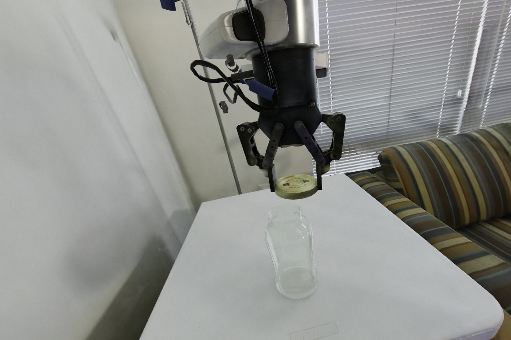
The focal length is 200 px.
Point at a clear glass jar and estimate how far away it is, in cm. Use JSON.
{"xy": [284, 234], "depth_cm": 31.2}
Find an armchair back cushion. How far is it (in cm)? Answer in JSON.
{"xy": [478, 178], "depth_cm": 75.6}
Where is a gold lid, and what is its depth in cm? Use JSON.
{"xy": [309, 188], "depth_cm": 27.1}
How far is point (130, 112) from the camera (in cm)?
77.8
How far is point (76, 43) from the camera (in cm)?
59.0
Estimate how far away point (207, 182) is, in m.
1.176
